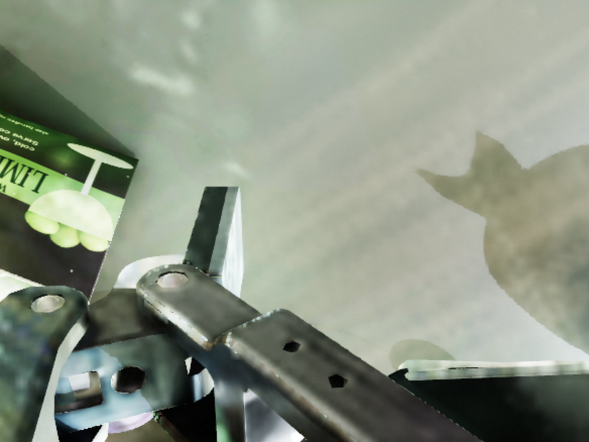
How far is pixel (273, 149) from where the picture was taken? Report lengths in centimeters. 38.2
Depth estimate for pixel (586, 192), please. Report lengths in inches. 15.6
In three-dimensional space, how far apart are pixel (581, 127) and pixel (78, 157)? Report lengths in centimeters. 25.4
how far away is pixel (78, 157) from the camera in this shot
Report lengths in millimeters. 363
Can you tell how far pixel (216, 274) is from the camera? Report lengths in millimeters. 125
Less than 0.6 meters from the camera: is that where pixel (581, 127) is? yes
